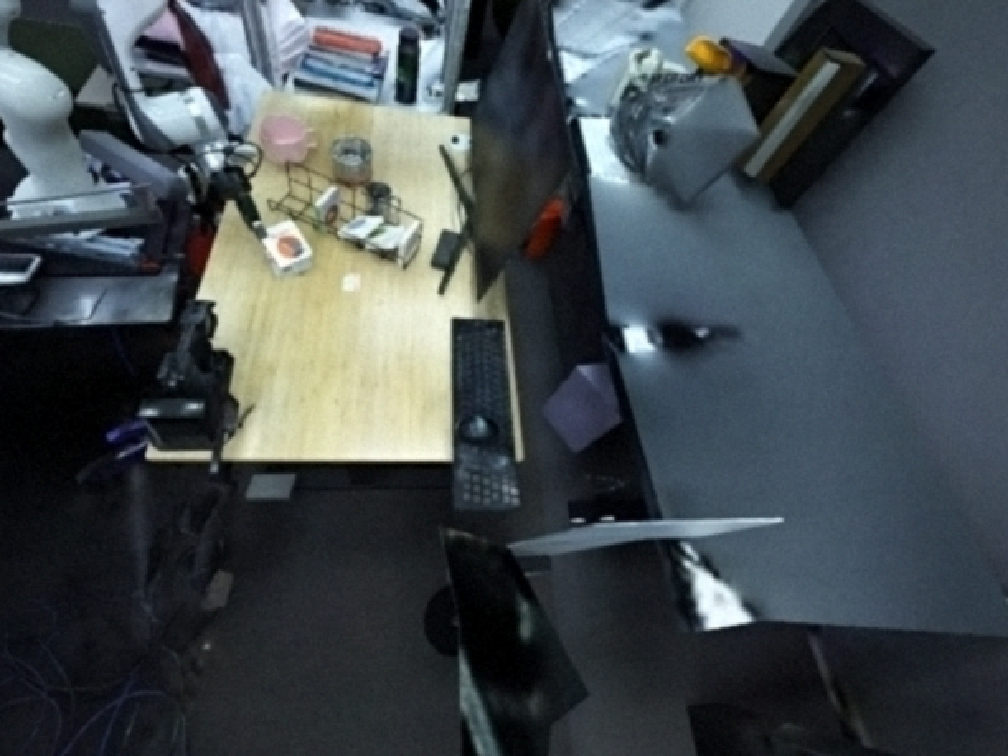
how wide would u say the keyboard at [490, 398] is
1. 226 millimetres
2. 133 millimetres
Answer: 2.
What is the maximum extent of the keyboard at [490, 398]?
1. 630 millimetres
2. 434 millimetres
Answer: 2.
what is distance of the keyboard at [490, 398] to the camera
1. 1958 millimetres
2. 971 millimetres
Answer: 2.
